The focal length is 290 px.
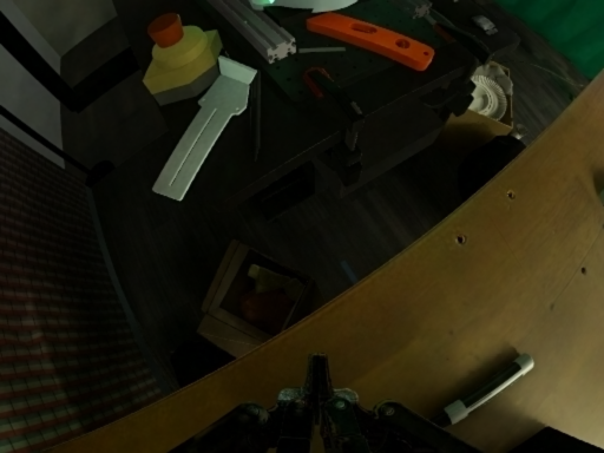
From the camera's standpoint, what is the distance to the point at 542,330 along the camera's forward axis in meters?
0.20

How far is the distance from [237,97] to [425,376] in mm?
346

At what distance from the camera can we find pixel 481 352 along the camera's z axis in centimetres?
20.3

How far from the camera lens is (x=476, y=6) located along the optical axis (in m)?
0.37

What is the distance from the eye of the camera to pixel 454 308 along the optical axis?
215 mm

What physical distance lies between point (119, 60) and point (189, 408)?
552 millimetres

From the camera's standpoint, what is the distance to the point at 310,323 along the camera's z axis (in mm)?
219

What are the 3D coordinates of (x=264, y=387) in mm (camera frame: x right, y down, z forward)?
(-30, 128, 207)

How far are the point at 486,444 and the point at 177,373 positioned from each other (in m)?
1.00

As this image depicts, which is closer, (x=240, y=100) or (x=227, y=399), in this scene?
(x=227, y=399)

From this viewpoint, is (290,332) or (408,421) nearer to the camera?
(408,421)

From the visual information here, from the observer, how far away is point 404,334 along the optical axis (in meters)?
0.21

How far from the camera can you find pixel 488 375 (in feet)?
0.64

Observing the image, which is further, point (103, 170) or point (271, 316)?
point (103, 170)

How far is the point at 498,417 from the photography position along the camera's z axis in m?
0.18

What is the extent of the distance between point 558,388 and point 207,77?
532mm

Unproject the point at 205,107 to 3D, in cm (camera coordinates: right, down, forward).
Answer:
(-11.4, -14.1, 31.4)
